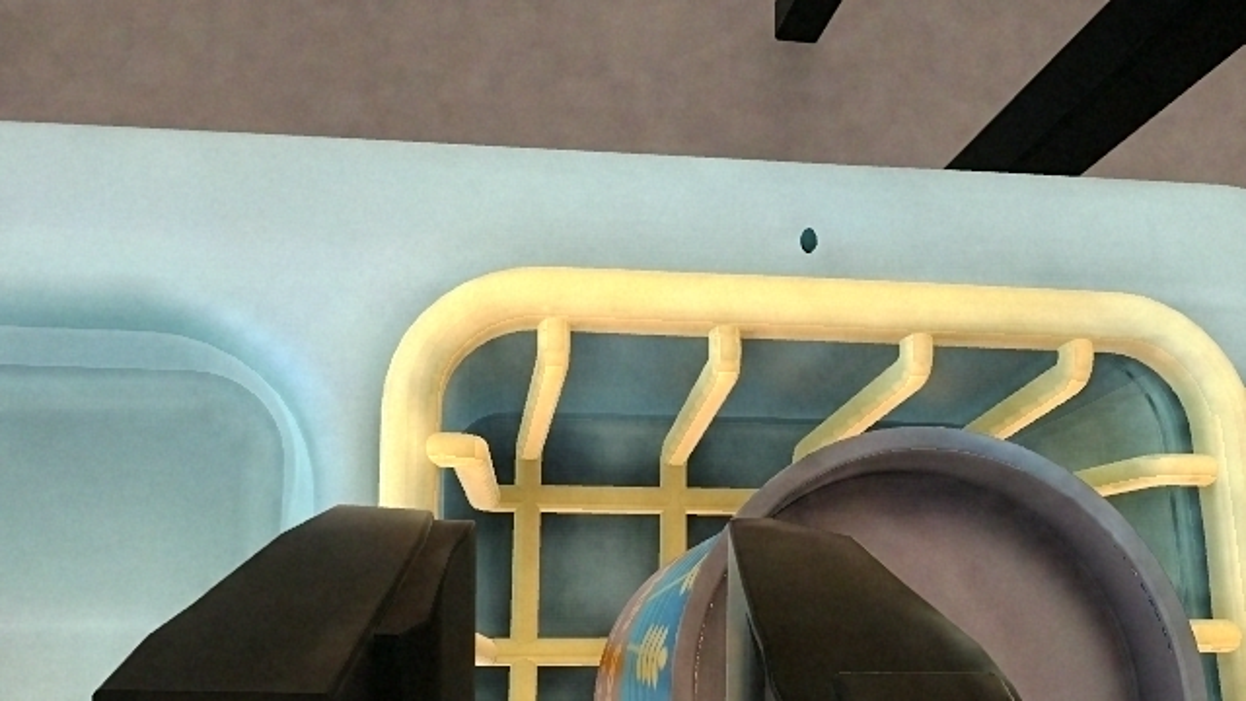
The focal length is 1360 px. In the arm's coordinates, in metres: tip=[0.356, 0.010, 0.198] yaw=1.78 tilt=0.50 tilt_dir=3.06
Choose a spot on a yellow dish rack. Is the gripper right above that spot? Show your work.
Yellow dish rack: pixel (795, 314)
Spot straight below the gripper: (520, 652)
Gap right in the image ≈ 0.035 m
Gap up in the image ≈ 0.047 m
Image right, in the arm's axes = (cos(yaw), sin(yaw)) = (cos(1.78), sin(1.78)) = (-0.208, 0.978)
Image up, in the arm's axes = (-sin(yaw), cos(yaw)) = (-0.978, -0.208)
Move = gap right × image right + gap up × image up = 0.035 × (-0.208, 0.978) + 0.047 × (-0.978, -0.208) = (-0.053, 0.024) m
Goal = tip + move = (0.356, 0.010) + (-0.053, 0.024) = (0.303, 0.034) m
Distance to move = √((-0.053)² + 0.024²) = 0.058 m
Lined up (within 0.02 m)? 0.058 ≥ 0.02, so no
